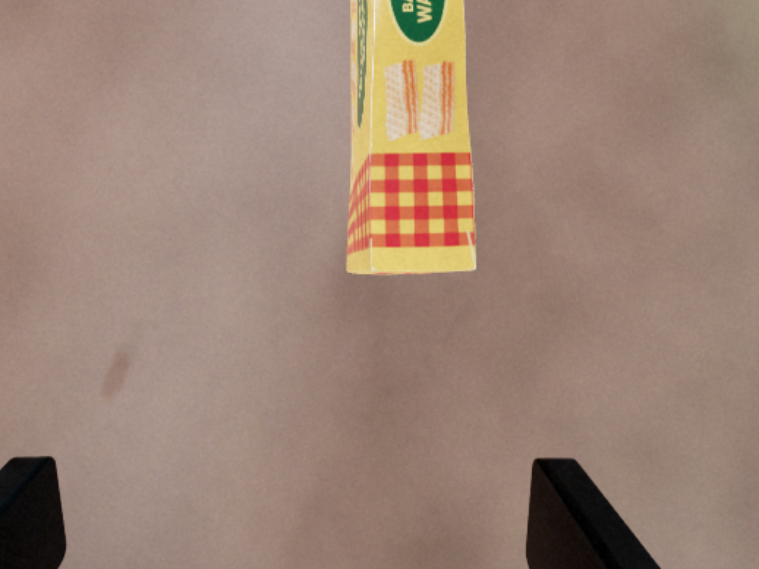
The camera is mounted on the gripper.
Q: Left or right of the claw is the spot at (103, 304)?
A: left
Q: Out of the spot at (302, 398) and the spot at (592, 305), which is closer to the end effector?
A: the spot at (302, 398)
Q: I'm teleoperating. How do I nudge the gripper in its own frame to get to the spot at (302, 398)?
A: left 1.5 cm / down 18.1 cm / forward 31.8 cm
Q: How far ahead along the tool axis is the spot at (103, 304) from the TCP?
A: 34.1 cm
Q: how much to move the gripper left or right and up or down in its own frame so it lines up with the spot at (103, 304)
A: left 20.5 cm / down 9.8 cm
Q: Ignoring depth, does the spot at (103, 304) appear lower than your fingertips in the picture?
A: no
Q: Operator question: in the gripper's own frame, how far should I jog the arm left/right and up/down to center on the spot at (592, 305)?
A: right 26.2 cm / down 10.1 cm
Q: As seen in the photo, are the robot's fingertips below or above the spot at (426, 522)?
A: above
